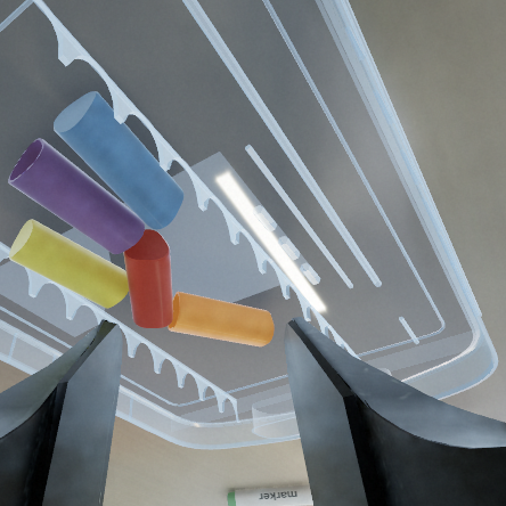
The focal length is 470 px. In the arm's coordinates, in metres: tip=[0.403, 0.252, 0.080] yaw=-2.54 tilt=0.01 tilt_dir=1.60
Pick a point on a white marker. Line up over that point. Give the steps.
White marker: at (236, 499)
Going straight down, the gripper lands at: (198, 283)
Error right in the image ≈ 0.021 m
Error up in the image ≈ -0.239 m
Image right, in the arm's axes = (cos(yaw), sin(yaw)) = (cos(-2.54), sin(-2.54)) = (-0.824, -0.566)
Image up, in the arm's axes = (-sin(yaw), cos(yaw)) = (0.566, -0.824)
Move = error right × image right + error up × image up = 0.021 × (-0.824, -0.566) + (-0.239) × (0.566, -0.824) = (-0.153, 0.185) m
Goal = tip + move = (0.403, 0.252) + (-0.153, 0.185) = (0.250, 0.437) m
Distance to move = √((-0.153)² + 0.185²) = 0.240 m
Lined up to begin with (within 0.02 m)? 0.240 ≥ 0.02, so no
